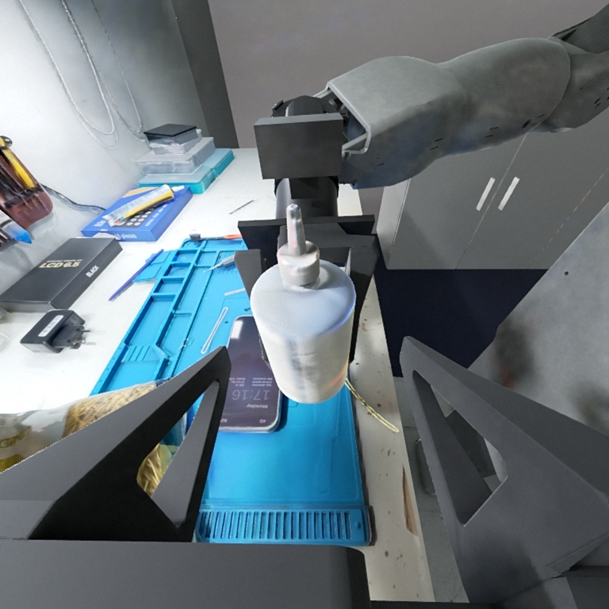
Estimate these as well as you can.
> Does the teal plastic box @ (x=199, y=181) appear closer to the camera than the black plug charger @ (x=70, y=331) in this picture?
No.
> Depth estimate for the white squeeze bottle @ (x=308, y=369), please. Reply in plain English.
The camera is 14.4 centimeters from the white squeeze bottle @ (x=308, y=369).
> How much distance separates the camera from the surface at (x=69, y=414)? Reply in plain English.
Depth: 21.3 centimeters.
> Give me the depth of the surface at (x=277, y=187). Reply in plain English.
22.9 centimeters, roughly.
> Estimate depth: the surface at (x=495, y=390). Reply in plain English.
Looks like 6.6 centimeters.
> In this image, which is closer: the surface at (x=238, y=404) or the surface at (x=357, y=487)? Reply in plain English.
That would be the surface at (x=357, y=487).
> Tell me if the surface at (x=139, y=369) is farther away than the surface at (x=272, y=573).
Yes.
